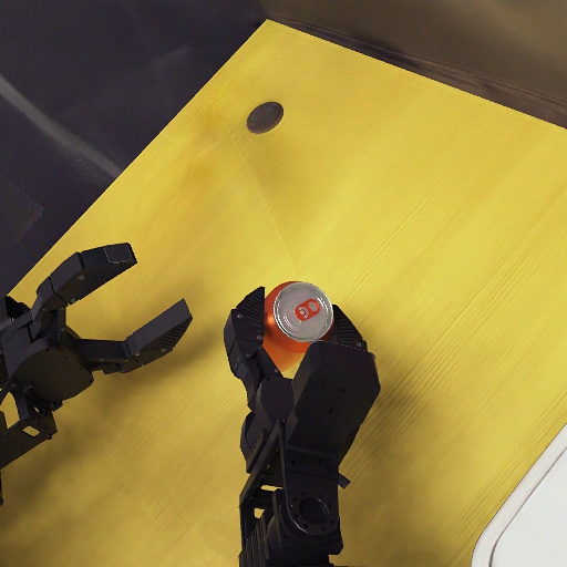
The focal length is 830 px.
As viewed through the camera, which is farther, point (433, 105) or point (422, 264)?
point (433, 105)

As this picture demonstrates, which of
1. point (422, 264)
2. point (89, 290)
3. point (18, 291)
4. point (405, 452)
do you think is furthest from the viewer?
point (18, 291)

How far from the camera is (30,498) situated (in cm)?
98.4

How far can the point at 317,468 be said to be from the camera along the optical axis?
0.551 metres

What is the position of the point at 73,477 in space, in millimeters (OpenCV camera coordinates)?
(-247, 229, 974)

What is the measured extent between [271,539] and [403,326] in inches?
15.92

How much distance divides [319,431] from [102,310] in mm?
613

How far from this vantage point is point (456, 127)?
101.0 centimetres

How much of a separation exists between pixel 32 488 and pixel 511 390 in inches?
22.50

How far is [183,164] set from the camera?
1.186 meters

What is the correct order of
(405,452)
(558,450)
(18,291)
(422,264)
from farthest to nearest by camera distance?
(18,291) > (422,264) > (405,452) > (558,450)

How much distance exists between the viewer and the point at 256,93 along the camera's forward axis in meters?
1.201

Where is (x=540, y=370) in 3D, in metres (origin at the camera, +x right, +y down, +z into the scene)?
(0.251, 0.085, 0.806)

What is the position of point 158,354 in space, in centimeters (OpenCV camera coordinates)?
(-12.9, 7.4, 85.5)

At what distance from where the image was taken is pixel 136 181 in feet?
3.969

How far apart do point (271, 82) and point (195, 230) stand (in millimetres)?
261

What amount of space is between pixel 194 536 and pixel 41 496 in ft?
0.732

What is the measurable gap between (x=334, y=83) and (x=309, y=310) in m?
0.517

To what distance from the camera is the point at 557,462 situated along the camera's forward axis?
1.503ft

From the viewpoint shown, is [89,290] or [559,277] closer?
[89,290]

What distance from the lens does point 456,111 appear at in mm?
1024

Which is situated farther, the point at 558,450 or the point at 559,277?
the point at 559,277

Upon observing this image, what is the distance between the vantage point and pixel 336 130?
109.4cm
